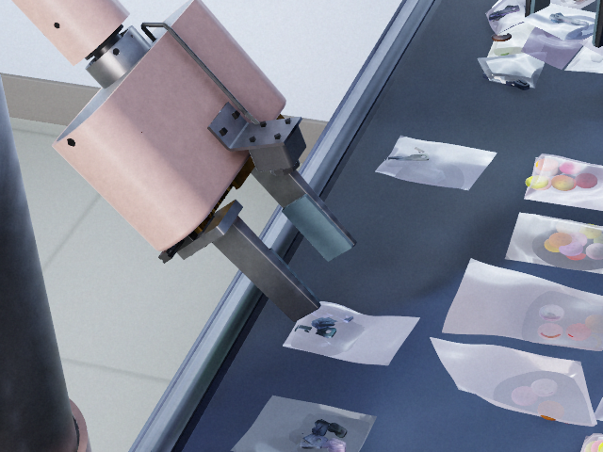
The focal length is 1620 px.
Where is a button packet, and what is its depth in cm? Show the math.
Location: (492, 375)
Edges: (444, 367), (588, 395)
Apparent size = √((588 - 444)² + (395 - 367)²) = 147 px
Actual size ≈ 8.2 cm
Depth = focal length · actual size / apparent size = 1620 · 8.2 / 147 = 90.4 cm
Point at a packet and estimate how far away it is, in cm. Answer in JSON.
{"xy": [545, 20], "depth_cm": 113.0}
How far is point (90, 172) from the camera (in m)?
0.860
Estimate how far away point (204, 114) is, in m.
0.898
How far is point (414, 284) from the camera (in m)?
1.003
